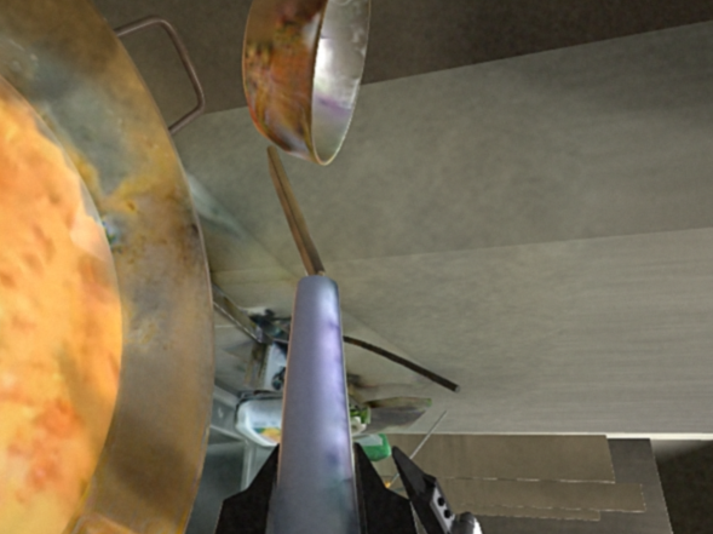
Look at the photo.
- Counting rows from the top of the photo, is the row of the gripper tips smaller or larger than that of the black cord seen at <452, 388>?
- Larger.
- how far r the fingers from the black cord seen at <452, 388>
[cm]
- 34.9 centimetres.
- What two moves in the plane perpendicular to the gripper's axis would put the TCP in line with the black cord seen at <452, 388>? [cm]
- 12.6 centimetres to the right, 14.9 centimetres down.
